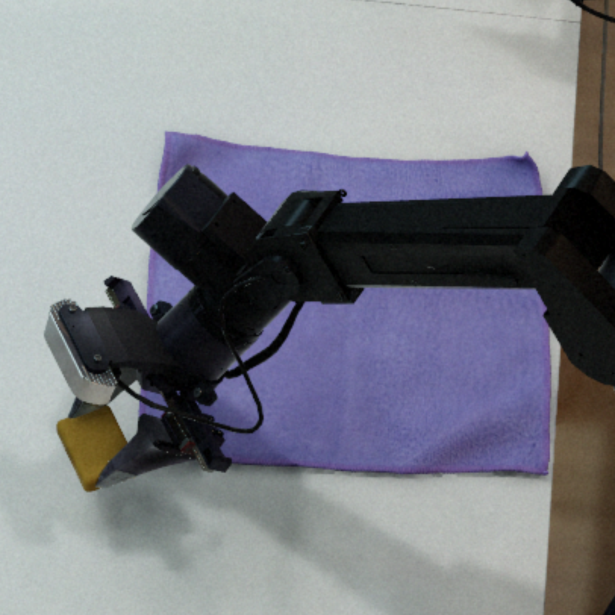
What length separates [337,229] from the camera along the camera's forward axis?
7.245 feet

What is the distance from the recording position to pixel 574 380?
136.20 inches

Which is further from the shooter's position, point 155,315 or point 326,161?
point 326,161

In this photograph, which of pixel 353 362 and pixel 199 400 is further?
pixel 353 362

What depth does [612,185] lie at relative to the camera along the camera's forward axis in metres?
2.110

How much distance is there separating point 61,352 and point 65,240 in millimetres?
294

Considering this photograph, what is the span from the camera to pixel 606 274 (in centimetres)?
211.6

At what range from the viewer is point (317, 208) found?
2232mm

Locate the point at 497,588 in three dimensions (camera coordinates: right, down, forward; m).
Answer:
(0.134, 0.198, 2.402)

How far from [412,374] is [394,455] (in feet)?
0.247

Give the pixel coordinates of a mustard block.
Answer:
(96, 437)

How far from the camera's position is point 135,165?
2.626 metres

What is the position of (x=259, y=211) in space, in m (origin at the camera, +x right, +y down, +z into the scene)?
(-0.036, -0.073, 2.600)

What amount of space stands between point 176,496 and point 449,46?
492 millimetres

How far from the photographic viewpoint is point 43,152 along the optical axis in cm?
263.0

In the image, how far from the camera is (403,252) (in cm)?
217.5

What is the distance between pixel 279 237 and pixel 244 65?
491 millimetres

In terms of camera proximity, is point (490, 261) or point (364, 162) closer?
point (490, 261)
